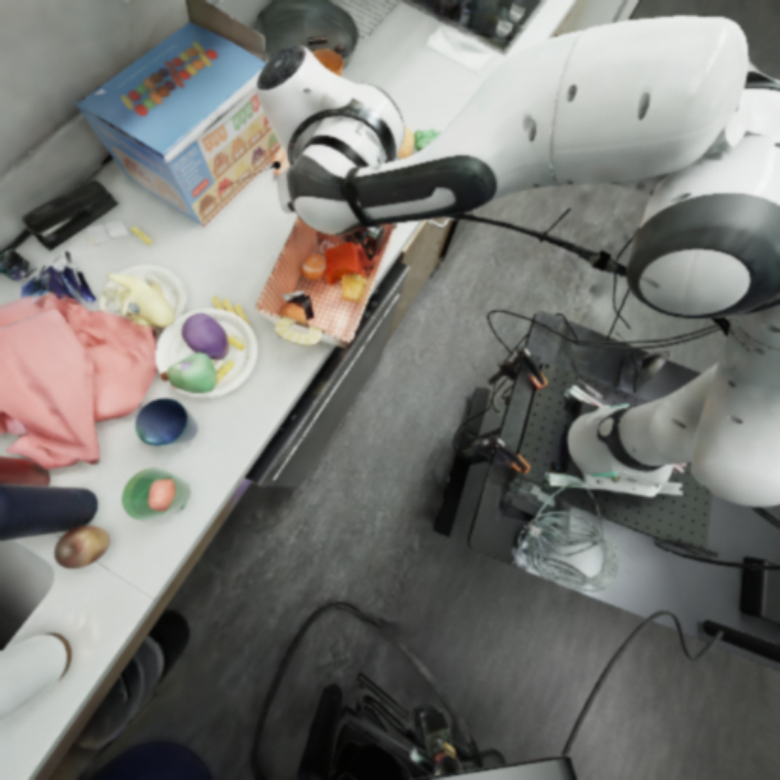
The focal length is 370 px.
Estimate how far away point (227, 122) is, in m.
0.678
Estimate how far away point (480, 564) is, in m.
1.480
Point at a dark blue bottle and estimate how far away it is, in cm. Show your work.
Position in the image: (70, 503)
Edge pixels: (48, 486), (48, 534)
Size in pixels = 534 − 486 = 48 px
Actual size ≈ 7.1 cm
Depth = focal length × actual size / size in pixels = 370 × 7.1 / 48 = 54.7 cm
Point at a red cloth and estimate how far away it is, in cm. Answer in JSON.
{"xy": [66, 372], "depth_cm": 58.3}
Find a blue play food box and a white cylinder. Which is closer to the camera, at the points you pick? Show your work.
Blue play food box: pixel (197, 110), depth ≈ 63.8 cm
White cylinder: pixel (41, 655), depth ≈ 51.1 cm
Compare the depths: 51.1 < 63.8
Closer to the camera: white cylinder
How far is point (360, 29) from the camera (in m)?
0.970
